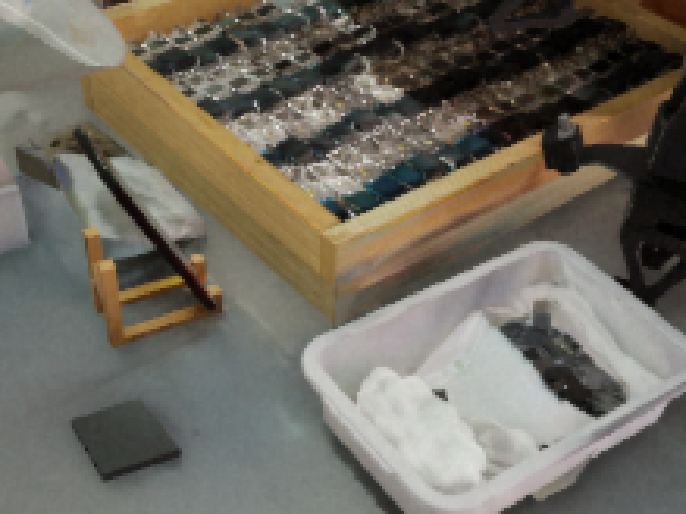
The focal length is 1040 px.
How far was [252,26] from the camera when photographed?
101.8cm

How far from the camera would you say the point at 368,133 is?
88.5 centimetres

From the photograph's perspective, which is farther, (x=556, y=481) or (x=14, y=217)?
(x=14, y=217)

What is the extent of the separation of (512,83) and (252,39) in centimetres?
24.6

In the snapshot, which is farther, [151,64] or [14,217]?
[151,64]

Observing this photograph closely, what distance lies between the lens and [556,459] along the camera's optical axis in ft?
2.061

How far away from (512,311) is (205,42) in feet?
1.346

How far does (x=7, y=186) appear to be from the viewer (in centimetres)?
81.6

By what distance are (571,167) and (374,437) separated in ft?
0.893

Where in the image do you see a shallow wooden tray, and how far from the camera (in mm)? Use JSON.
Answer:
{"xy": [292, 214], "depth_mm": 775}

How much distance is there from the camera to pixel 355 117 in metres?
0.899

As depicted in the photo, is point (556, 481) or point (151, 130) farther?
point (151, 130)

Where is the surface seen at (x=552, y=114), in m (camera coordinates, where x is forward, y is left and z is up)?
(0.920, -0.182, 0.123)

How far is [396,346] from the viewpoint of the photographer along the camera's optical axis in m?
0.735

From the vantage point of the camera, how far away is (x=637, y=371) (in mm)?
742

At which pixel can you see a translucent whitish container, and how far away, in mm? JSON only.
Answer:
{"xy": [1, 26], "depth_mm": 839}

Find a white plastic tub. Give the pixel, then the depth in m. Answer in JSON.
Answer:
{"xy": [352, 346], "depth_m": 0.707}

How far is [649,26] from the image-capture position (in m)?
1.032

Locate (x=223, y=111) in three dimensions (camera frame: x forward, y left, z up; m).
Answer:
(0.898, 0.102, 0.124)

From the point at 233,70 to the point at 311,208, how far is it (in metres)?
0.243
